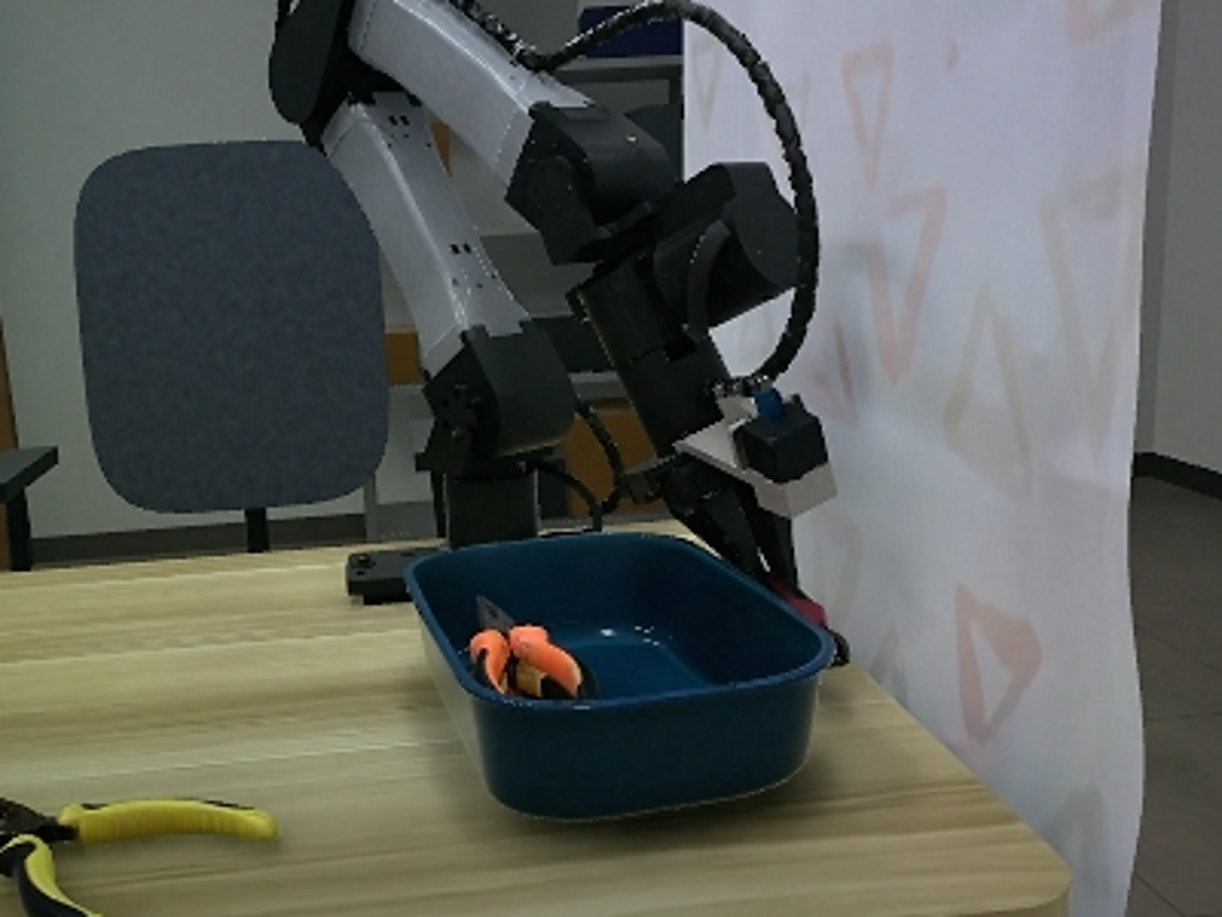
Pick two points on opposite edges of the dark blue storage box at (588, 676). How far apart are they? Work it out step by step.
Physical span: about 17.3 cm
Endpoints: (440, 692), (836, 650)
Span in pixels = sqrt((836 - 440)^2 + (692 - 650)^2) = 398 px
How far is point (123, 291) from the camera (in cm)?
186.3
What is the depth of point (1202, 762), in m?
2.109
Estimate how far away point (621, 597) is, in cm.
70.5
